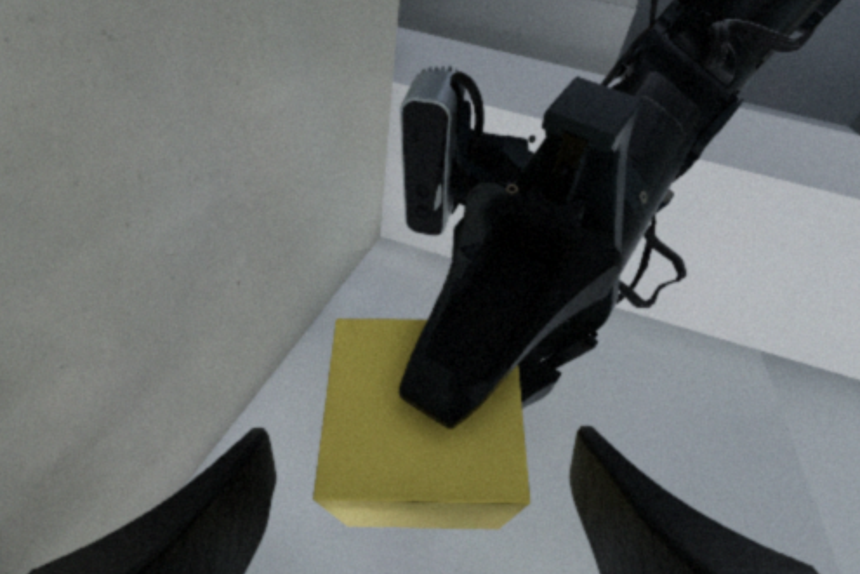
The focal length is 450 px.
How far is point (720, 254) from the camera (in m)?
0.88
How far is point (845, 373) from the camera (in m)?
0.96
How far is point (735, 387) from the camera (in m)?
0.90
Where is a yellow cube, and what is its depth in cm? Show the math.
Position in the image: (372, 472)
Edges: (323, 421), (522, 425)
Size in pixels = sqrt((522 - 323)**2 + (425 - 421)**2) = 199 px
Physical size ~ 5.9 cm
Depth = focal length * physical size / size in pixels = 450 * 5.9 / 199 = 13.3 cm
